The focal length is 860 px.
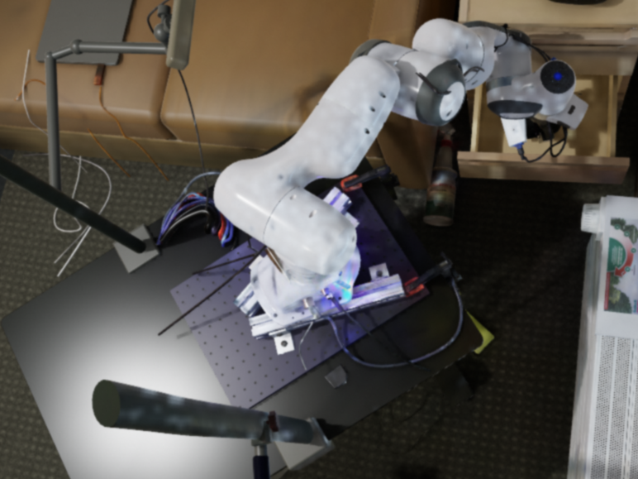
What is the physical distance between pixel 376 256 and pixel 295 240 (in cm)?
45.1

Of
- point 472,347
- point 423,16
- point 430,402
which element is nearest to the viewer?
point 472,347

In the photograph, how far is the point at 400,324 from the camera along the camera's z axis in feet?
5.642

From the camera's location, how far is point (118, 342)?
183.5 centimetres

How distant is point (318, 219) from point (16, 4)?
1.579 meters

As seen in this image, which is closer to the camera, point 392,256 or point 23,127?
point 392,256

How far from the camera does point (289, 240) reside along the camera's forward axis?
133.5cm

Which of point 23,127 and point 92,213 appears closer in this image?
point 92,213

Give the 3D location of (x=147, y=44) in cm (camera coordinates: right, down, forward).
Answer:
(-30.3, -34.5, 153.3)

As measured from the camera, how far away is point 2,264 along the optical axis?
2.782 metres

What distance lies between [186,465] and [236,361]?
22.9cm

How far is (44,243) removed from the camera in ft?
9.088

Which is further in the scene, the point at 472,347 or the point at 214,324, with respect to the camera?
the point at 214,324

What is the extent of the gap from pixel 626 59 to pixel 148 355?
1227mm

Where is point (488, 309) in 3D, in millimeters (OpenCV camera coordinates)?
(482, 199, 2430)

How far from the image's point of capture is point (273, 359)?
1.744 meters

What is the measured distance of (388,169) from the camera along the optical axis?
1760 mm

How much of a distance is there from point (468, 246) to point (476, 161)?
1.689 feet

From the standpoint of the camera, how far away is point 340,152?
1355 millimetres

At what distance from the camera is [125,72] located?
2339mm

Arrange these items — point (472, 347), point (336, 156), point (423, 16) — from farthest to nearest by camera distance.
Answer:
point (423, 16), point (472, 347), point (336, 156)

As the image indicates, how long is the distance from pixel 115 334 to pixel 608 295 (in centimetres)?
104.1

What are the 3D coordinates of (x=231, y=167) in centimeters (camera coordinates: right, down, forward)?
(-14.0, -11.6, 138.9)
